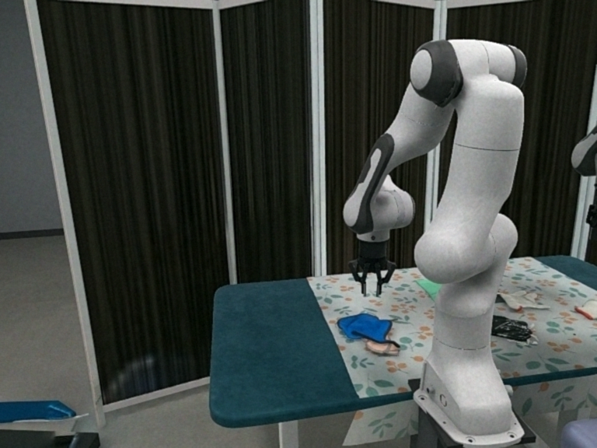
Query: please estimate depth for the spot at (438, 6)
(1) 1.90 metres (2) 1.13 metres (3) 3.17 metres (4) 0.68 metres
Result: 1
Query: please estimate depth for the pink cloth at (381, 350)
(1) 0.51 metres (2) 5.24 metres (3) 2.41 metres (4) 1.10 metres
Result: 4
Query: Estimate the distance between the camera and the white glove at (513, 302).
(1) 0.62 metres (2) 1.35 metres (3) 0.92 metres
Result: 2
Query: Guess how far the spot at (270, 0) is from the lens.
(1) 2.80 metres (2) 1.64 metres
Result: 2
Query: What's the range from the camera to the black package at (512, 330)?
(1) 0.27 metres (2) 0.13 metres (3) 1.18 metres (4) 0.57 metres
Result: 3
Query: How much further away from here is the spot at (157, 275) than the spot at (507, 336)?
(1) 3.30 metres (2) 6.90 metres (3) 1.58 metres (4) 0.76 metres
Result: 4
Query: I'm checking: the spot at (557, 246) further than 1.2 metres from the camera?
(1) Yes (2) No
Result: 1
